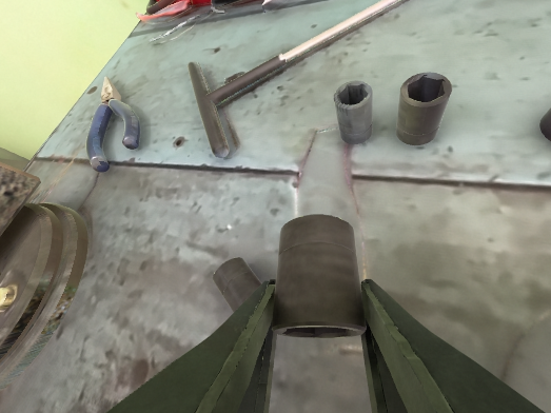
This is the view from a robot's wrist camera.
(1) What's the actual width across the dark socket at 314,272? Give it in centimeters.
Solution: Looks like 3.0 cm.
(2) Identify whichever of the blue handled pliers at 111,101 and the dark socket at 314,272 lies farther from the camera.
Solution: the blue handled pliers
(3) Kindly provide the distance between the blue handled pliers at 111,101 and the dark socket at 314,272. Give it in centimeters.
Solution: About 34.3 cm, straight-line.
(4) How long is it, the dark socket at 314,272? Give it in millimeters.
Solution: My estimate is 47 mm.
